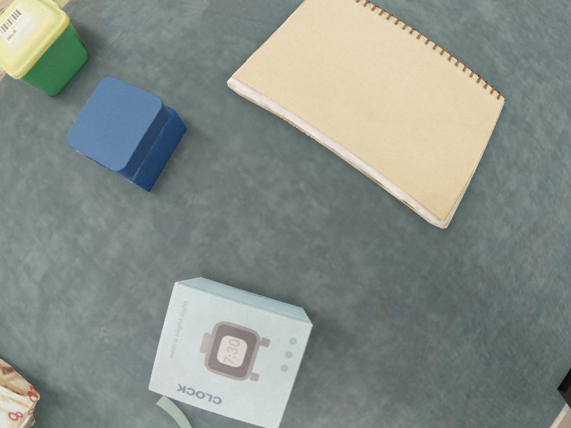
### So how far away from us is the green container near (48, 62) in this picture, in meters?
0.226 m

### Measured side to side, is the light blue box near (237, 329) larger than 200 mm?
no

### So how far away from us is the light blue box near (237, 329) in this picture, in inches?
7.5 in

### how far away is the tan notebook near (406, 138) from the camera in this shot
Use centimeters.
25.9 cm

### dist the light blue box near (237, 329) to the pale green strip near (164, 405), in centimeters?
11.7 cm

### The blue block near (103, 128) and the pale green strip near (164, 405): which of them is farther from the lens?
the pale green strip

